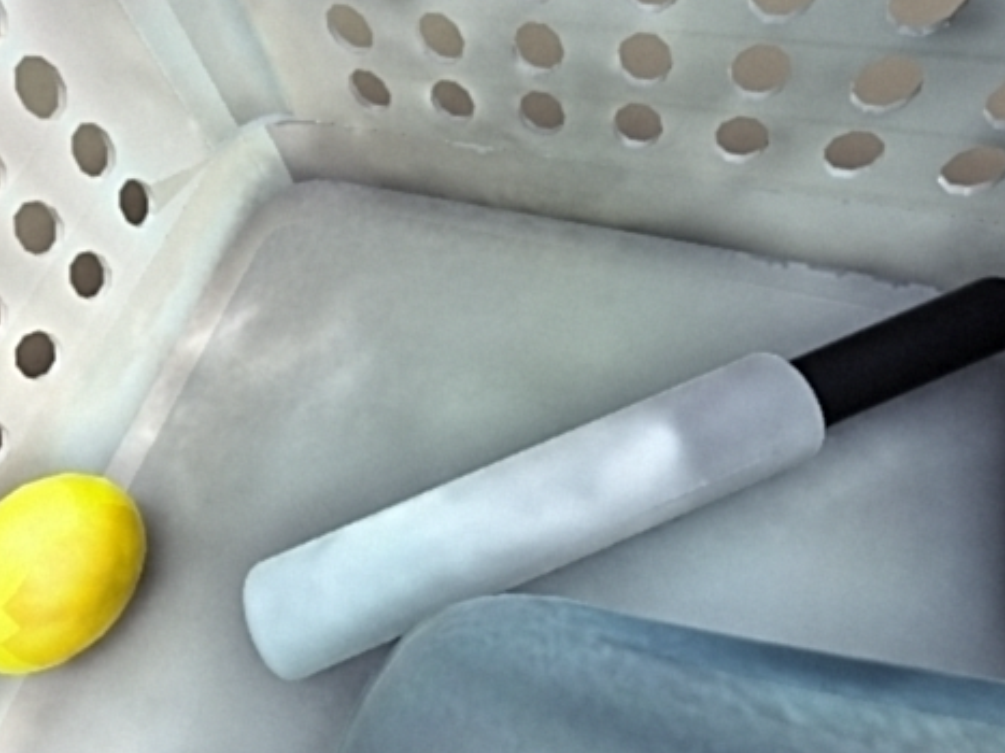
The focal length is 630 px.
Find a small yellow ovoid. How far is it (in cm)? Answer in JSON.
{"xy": [5, 594], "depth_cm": 7.0}
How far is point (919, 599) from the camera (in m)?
0.077
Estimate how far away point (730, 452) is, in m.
0.074
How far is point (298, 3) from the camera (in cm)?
8.9
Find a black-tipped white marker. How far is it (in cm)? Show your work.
Location: (747, 416)
Endpoints: (618, 410), (665, 520)
Size in pixels = sqrt((665 - 618)^2 + (520 - 410)^2) = 120 px
Physical size: about 1.4 cm
Distance = focal length * physical size / size in pixels = 630 * 1.4 / 120 = 7.3 cm
